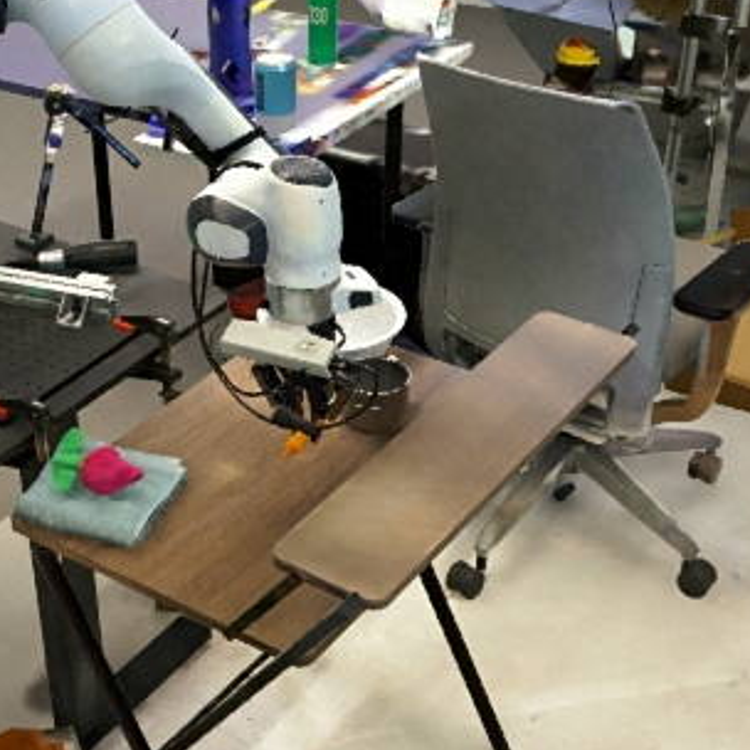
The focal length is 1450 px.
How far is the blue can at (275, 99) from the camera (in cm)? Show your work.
Physical size ≈ 14.3 cm
Edge pixels: (275, 51), (275, 133)
Size in the image = 133 - 51 = 82 px
Distance from the camera = focal length × physical size / size in the image = 1450 × 14.3 / 82 = 252.9 cm
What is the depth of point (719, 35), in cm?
309.3
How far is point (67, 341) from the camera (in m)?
2.07
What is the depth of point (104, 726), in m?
2.40
